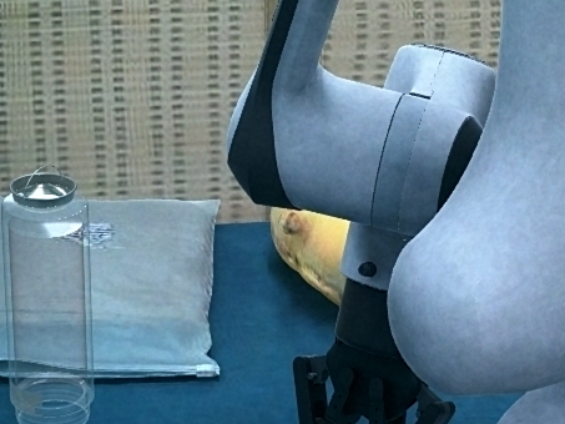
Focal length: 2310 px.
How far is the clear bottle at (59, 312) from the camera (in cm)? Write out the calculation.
Actual size ≈ 6.7 cm
Edges: (6, 314), (92, 311)
Size in the image = sqrt((92 - 6)^2 + (314 - 311)^2) = 86 px
Distance = focal length * actual size / size in the image = 2310 * 6.7 / 86 = 180.0 cm
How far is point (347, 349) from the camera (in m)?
1.729
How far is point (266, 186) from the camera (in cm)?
159.0
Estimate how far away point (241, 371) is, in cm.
196.8
